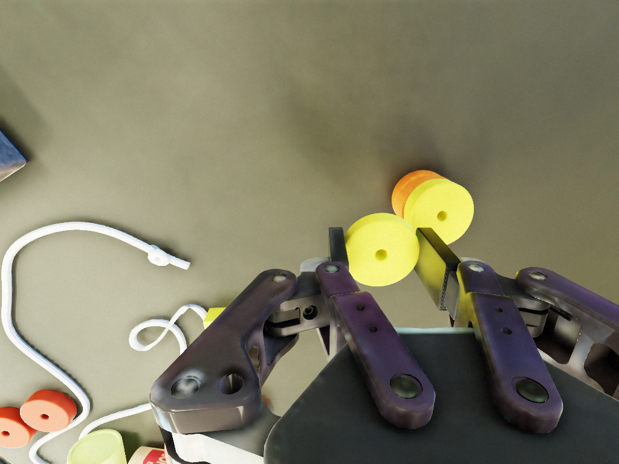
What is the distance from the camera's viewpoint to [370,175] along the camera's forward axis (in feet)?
0.679

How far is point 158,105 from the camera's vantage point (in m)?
0.191

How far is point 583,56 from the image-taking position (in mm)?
183

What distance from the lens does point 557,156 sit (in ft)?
0.668

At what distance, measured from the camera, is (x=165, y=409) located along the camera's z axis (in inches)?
2.89

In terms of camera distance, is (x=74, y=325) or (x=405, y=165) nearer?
(x=405, y=165)

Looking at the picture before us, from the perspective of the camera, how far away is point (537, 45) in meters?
0.181

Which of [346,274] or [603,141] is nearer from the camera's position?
[346,274]

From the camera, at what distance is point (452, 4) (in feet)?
0.570

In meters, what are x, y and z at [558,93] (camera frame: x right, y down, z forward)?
(0.135, -0.075, 0.191)

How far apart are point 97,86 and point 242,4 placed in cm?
8.8

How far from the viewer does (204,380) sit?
0.260 ft

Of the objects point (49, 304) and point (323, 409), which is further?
point (49, 304)

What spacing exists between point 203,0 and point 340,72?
0.248ft

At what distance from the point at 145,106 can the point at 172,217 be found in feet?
0.211

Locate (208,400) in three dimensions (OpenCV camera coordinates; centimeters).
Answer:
(-2.2, 3.6, 7.5)

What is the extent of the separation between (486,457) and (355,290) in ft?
0.177
